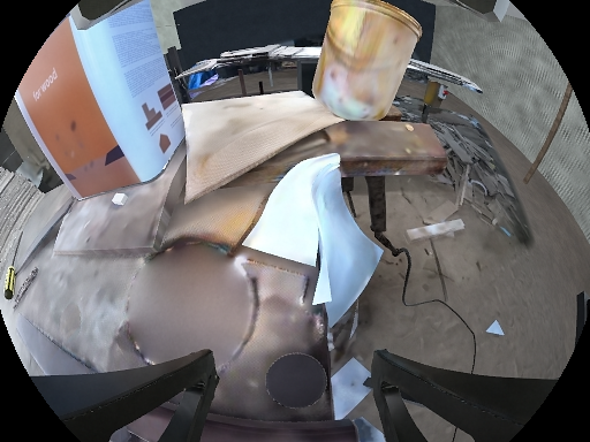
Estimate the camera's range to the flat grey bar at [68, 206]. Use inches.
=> 6.8
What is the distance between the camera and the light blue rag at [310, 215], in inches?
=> 5.8
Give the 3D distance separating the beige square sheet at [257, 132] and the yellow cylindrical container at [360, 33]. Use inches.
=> 5.1
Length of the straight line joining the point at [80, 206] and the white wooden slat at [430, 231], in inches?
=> 66.3
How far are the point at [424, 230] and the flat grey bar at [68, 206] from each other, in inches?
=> 66.1
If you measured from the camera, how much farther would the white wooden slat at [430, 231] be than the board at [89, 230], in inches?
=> 45.1
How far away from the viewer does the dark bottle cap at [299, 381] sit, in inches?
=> 3.2
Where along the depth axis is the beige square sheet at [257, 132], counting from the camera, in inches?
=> 6.9
